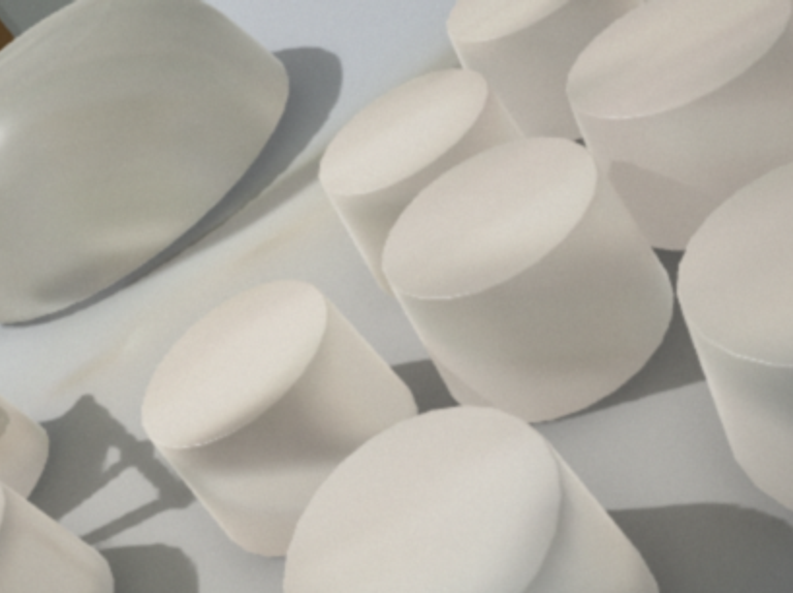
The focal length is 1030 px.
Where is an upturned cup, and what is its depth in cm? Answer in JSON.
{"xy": [569, 264], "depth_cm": 18.5}
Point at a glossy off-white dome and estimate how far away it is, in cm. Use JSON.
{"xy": [128, 134], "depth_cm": 34.2}
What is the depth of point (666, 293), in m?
0.204
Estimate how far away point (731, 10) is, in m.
0.207
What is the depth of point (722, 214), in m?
0.166
